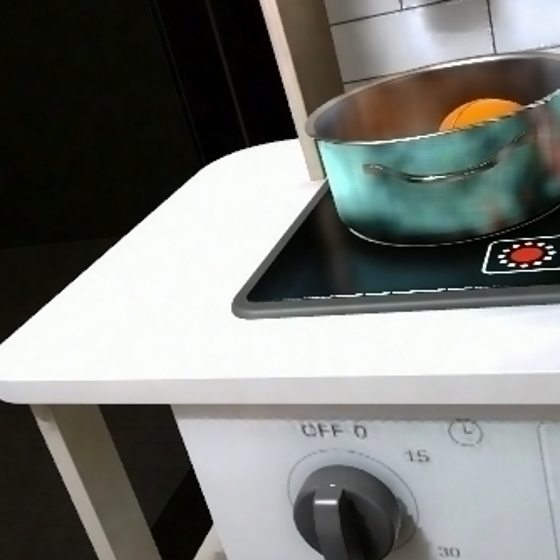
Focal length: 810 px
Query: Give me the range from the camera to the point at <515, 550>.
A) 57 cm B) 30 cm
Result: B
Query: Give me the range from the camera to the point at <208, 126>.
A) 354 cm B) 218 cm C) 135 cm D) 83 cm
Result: C
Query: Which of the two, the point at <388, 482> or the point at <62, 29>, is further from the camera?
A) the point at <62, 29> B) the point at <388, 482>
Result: A
